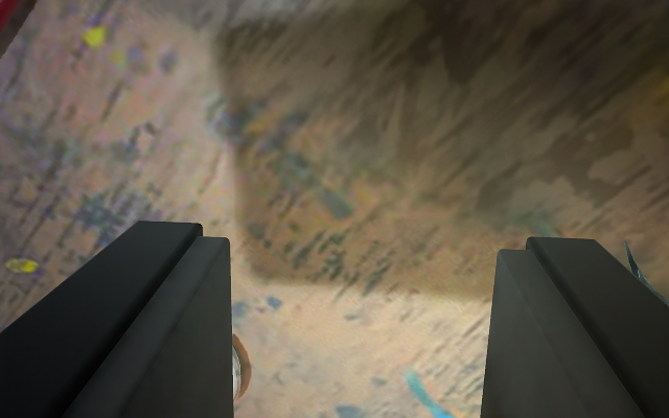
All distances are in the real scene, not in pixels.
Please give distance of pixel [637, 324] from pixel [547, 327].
0.6 centimetres

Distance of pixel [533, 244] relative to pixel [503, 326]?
0.9 centimetres

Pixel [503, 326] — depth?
5.9 centimetres

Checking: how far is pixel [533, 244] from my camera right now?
6.2 centimetres

